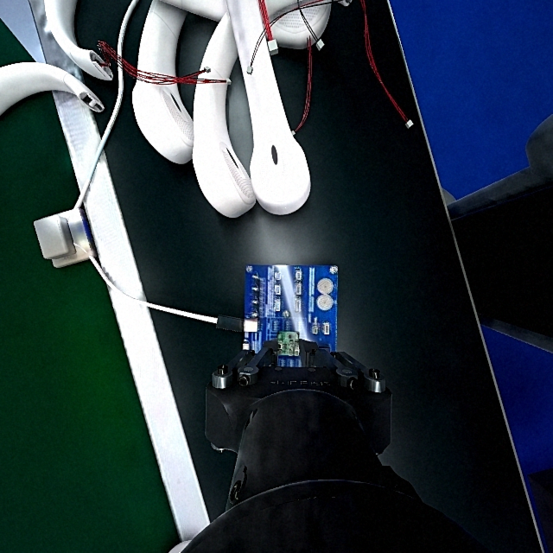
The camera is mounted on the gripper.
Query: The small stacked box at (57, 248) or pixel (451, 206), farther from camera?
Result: pixel (451, 206)
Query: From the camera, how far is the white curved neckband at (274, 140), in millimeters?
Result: 228 millimeters
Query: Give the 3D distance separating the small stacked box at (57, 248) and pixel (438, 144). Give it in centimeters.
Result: 136.1 centimeters
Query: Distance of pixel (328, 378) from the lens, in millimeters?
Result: 121 millimeters
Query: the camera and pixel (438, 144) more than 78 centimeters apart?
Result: yep
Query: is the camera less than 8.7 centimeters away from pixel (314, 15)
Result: nope
